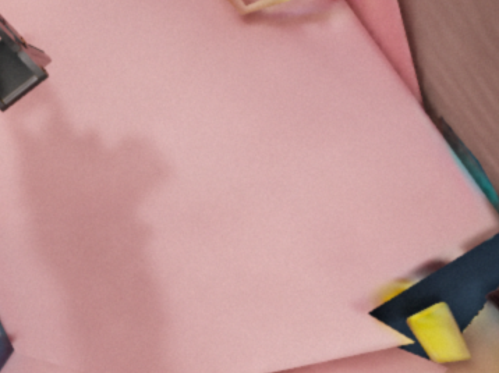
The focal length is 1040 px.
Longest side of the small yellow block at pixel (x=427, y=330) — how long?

That's around 3.7 centimetres.

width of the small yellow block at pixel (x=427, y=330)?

Approximately 2.6 centimetres.

